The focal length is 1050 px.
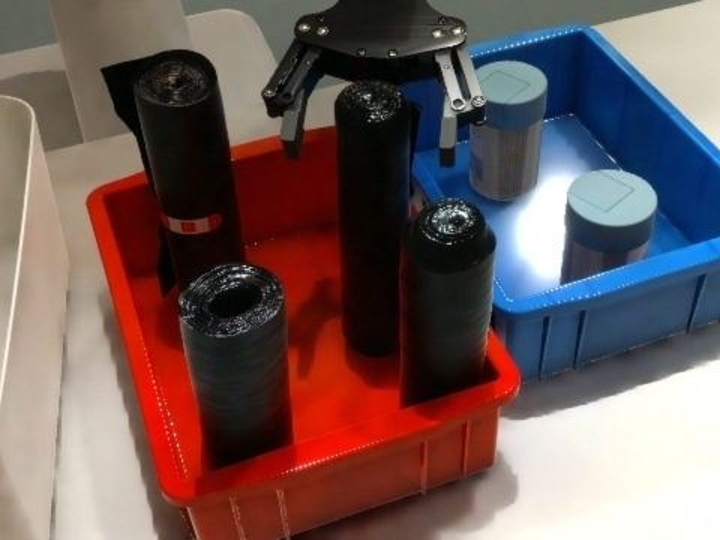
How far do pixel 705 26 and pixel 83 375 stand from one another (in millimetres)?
577

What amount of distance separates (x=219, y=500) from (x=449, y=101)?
22.5 cm

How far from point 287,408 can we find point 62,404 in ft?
0.605

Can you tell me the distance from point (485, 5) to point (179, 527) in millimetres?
1802

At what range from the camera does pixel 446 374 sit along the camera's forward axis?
1.654 ft

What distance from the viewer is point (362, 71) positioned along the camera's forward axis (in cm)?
55.0

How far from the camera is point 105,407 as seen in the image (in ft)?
2.000

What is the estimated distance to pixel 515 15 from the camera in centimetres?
214.1

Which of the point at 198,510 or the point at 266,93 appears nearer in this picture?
the point at 198,510

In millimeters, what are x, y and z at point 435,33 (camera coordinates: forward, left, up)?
(541, -39, 122)

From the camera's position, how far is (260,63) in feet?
5.099

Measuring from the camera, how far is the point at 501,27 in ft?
6.925

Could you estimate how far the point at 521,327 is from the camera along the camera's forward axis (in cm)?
56.8

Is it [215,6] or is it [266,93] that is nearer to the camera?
[266,93]

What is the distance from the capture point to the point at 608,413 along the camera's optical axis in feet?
1.924

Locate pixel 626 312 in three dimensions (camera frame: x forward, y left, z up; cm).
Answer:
(59.4, -15.0, -2.4)

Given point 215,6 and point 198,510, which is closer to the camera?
point 198,510

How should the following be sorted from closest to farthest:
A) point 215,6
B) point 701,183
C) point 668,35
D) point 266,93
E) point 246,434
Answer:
point 246,434
point 266,93
point 701,183
point 668,35
point 215,6

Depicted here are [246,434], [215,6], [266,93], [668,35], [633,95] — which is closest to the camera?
[246,434]

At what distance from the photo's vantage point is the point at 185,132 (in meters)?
0.551

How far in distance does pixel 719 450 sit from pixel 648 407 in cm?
4.4

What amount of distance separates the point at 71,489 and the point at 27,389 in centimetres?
8.1

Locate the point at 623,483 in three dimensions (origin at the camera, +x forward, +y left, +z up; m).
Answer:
(0.552, -0.138, -0.112)
